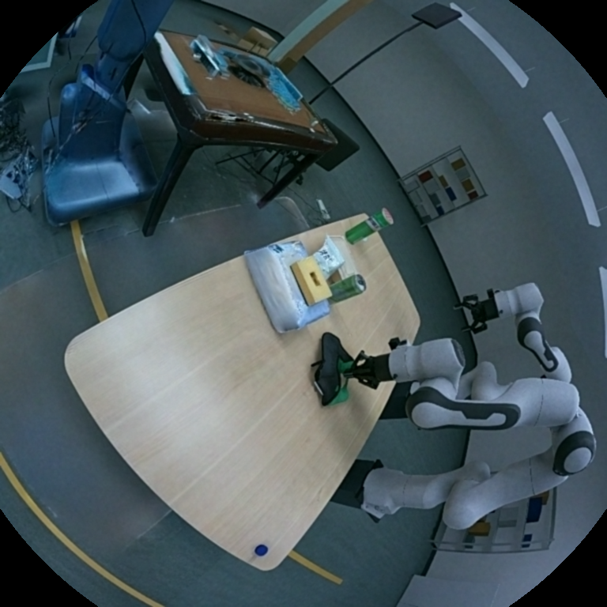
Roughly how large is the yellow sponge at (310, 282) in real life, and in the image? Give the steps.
Actual size ≈ 10.3 cm
Edge pixels: (301, 259), (319, 301)
Apparent size = √((319 - 301)² + (301 - 259)²) = 46 px
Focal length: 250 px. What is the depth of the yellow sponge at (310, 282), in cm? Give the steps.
Depth = focal length × actual size / apparent size = 250 × 10.3 / 46 = 56.0 cm
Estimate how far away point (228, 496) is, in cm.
40.2
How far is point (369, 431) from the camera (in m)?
0.761
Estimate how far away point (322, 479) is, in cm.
57.4
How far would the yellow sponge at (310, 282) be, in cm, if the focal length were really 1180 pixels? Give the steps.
Depth = focal length × actual size / apparent size = 1180 × 10.3 / 46 = 264.2 cm
